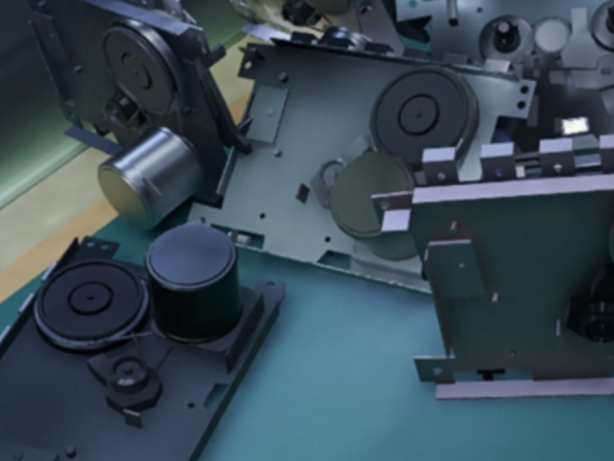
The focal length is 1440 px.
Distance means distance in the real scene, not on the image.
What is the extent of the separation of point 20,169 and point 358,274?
0.203 metres

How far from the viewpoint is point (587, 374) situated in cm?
45.6

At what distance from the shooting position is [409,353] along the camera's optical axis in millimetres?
486

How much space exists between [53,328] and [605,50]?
0.744 feet

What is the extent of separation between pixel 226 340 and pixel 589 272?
0.129m

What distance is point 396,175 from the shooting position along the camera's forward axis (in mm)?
479

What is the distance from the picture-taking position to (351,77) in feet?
1.786

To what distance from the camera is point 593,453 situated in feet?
1.431

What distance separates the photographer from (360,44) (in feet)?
1.899

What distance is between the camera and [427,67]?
519 mm

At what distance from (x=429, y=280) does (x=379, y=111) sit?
109 millimetres

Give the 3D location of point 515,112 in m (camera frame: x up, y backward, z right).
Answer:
(0.042, -0.510, 0.074)

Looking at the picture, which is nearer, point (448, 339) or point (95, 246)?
point (448, 339)

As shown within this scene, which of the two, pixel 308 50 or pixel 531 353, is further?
pixel 308 50

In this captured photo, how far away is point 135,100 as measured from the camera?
557 mm

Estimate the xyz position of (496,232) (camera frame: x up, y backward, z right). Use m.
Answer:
(-0.001, -0.422, 0.056)

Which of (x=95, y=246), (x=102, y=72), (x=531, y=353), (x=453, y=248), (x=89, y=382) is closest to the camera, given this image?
(x=453, y=248)

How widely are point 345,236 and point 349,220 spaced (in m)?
0.043

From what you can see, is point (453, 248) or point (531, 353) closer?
point (453, 248)

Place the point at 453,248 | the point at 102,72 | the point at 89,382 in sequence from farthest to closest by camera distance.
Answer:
the point at 102,72 > the point at 89,382 > the point at 453,248

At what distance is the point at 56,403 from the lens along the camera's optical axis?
48.5cm

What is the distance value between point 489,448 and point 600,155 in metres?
0.102

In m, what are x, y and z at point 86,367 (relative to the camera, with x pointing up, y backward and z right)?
(-0.047, -0.496, -0.076)
